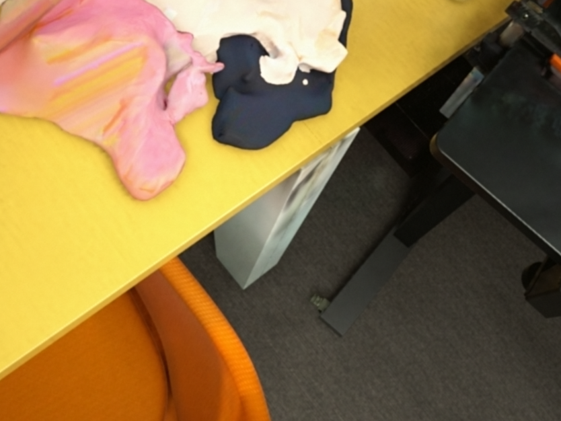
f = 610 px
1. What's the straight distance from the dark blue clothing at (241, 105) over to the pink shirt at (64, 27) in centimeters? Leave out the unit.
20.3
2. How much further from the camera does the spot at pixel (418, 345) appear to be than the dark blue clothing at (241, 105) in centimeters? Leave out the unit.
72.9
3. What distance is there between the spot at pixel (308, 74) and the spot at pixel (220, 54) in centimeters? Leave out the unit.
11.3
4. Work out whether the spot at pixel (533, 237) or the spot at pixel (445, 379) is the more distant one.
spot at pixel (445, 379)
